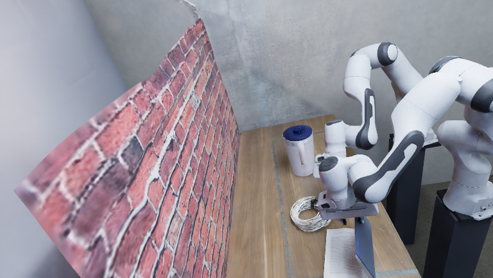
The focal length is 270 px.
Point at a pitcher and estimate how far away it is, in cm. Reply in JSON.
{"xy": [303, 154], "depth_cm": 139.1}
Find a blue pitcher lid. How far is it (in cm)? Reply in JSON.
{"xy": [304, 130], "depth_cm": 144.7}
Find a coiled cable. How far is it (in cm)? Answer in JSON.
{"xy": [305, 224], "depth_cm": 122.0}
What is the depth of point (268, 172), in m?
1.66
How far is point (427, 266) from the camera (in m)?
1.47
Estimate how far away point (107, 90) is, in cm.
177.3
